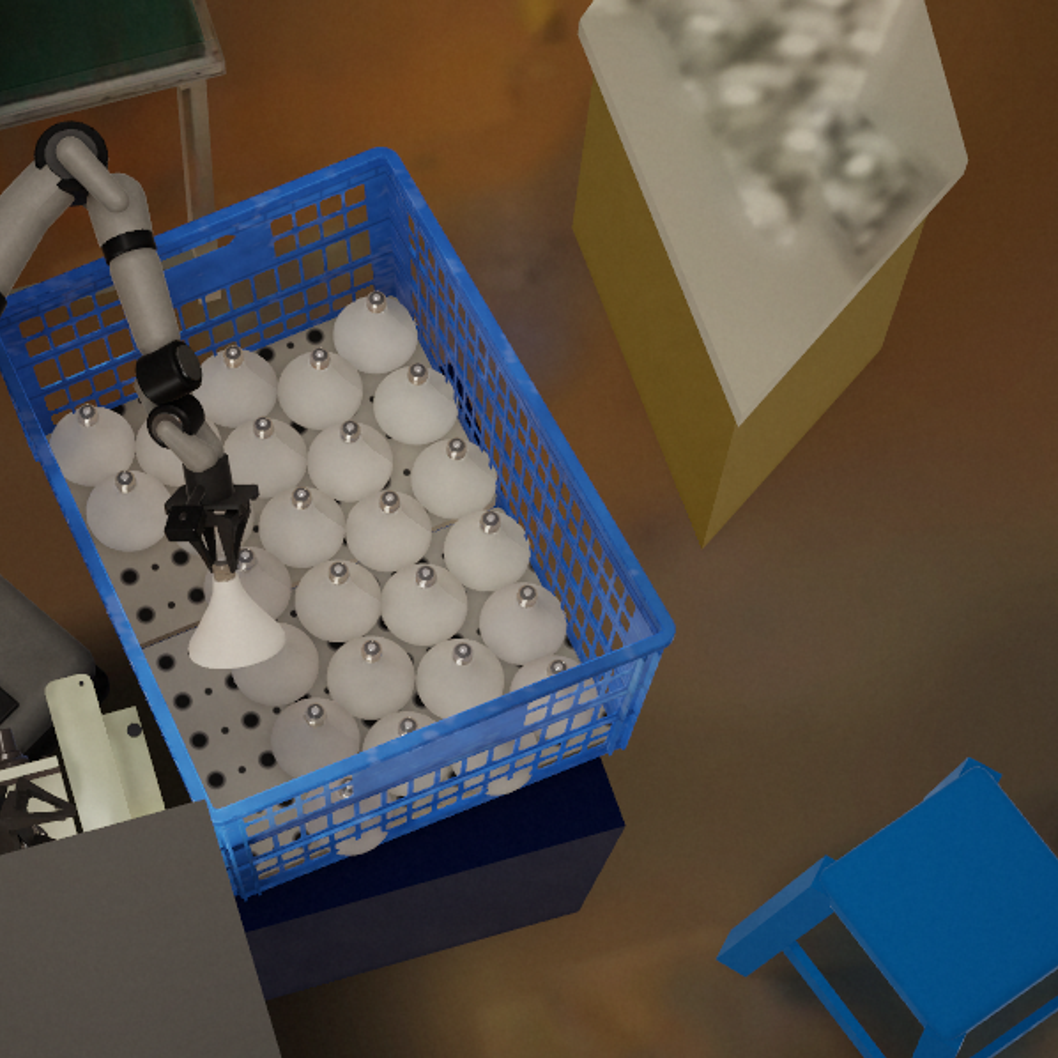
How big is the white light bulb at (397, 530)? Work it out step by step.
Actual size ≈ 12.1 cm
Endpoints: (345, 530), (431, 530)
Size in the image = 431 - 345 = 86 px
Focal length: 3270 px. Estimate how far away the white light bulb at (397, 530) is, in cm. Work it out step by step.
Depth = focal length * actual size / size in the image = 3270 * 12.1 / 86 = 460.1 cm
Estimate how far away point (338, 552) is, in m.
4.556
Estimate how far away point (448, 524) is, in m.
4.590
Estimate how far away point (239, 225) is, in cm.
433.8
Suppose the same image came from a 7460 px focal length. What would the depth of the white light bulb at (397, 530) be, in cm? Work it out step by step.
Depth = focal length * actual size / size in the image = 7460 * 12.1 / 86 = 1049.6 cm
